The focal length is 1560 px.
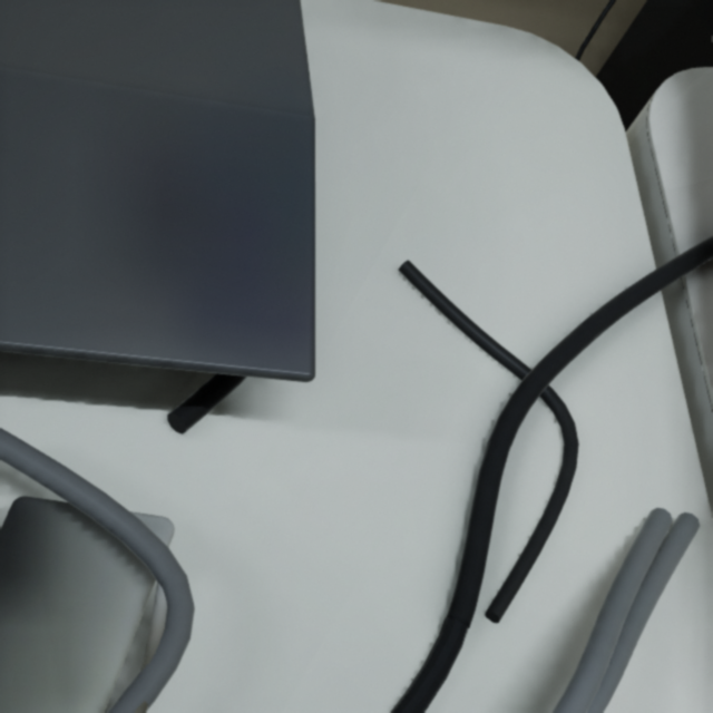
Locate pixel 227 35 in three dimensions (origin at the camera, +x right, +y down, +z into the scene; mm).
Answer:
(-30, -75, 364)

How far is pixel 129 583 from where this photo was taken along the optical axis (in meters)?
0.331

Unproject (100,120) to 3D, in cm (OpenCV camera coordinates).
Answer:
(-5.6, -5.1, 34.0)

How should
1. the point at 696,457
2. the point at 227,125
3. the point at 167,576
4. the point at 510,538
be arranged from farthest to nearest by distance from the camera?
the point at 696,457 → the point at 510,538 → the point at 227,125 → the point at 167,576

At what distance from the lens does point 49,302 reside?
324 millimetres

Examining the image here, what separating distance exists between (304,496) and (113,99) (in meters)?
0.102

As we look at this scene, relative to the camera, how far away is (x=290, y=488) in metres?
0.368

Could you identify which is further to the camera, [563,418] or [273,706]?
[563,418]

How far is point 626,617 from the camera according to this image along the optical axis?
35.9 cm

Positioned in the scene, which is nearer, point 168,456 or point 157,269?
point 157,269

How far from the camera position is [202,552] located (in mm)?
351

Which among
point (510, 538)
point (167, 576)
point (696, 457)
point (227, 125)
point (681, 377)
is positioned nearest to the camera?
point (167, 576)

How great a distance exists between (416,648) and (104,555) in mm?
76

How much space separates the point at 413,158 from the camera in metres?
0.439

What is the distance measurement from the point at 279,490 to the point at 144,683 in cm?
7.2

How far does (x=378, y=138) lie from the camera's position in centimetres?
43.9

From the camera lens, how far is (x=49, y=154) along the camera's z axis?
1.094 feet

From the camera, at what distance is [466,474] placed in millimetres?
387

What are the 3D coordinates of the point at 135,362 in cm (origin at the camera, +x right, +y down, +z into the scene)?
(-4.7, 0.1, 32.7)

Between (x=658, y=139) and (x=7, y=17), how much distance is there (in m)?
0.217

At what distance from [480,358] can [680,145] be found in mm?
118

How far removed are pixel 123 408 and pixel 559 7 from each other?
1364 mm

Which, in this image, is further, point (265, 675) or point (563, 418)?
point (563, 418)
